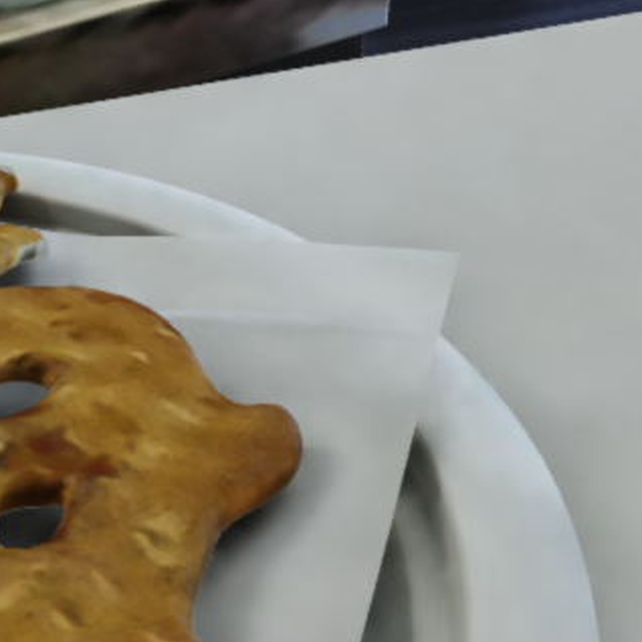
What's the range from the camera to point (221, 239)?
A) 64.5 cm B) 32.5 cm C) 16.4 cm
C
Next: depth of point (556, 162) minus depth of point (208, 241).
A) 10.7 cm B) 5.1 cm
B
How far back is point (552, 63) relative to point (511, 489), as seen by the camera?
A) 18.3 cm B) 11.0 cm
B
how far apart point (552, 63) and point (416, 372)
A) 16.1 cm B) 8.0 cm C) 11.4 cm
C
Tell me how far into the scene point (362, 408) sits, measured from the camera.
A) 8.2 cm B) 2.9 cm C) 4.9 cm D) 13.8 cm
D
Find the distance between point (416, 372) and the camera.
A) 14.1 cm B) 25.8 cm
A
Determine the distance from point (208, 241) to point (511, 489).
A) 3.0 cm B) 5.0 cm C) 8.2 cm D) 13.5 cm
B
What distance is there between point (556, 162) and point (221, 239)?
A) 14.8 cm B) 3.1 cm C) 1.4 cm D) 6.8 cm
D
